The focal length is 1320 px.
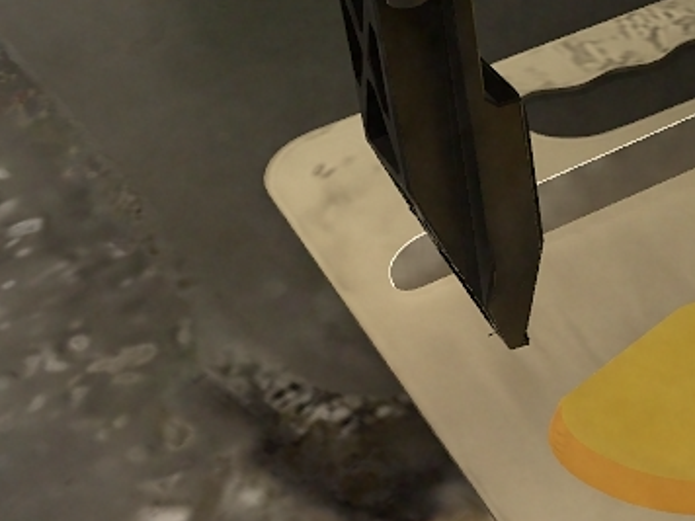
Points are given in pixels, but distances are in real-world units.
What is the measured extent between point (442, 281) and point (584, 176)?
0.140ft

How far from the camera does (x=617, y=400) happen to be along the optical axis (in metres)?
0.241

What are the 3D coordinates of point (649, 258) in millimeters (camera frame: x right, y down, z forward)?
(62, -1, 277)

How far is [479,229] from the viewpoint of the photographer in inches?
7.13

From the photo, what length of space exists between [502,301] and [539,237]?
0.55 inches

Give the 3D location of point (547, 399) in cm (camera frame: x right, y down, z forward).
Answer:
(3.7, 2.6, 25.1)

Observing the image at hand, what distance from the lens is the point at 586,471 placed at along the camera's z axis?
9.20 inches

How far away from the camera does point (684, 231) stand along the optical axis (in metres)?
0.282

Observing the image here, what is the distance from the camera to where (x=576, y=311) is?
269mm

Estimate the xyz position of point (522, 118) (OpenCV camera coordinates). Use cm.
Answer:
(2.2, -1.8, 17.0)

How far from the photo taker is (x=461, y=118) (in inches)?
6.72

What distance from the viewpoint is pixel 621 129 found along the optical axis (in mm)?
315

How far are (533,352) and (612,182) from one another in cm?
5.2

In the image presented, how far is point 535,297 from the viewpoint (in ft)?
0.898

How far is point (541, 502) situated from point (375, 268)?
7.5 cm

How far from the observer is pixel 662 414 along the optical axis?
0.777ft
